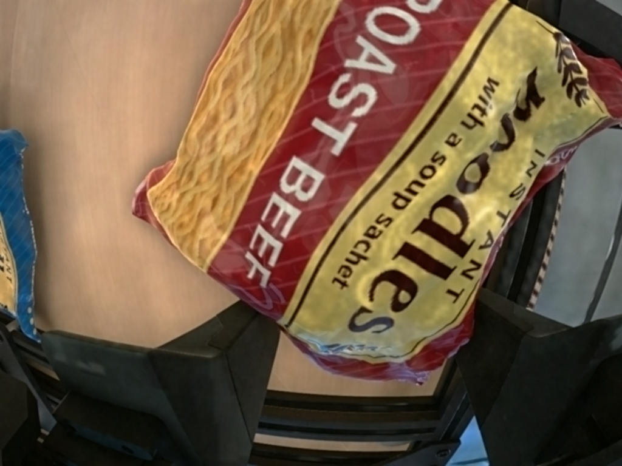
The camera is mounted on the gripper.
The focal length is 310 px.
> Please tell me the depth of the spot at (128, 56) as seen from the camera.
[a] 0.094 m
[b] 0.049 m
a
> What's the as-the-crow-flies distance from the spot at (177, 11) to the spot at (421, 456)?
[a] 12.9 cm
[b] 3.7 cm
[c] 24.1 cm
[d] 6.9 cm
c
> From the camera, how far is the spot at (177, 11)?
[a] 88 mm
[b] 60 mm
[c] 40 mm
a
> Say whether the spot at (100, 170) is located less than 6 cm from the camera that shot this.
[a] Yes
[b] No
b
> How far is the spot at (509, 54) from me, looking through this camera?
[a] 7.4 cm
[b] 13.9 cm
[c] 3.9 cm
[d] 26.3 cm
c
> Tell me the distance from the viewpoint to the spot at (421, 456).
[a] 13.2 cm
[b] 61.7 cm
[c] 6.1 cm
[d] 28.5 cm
a
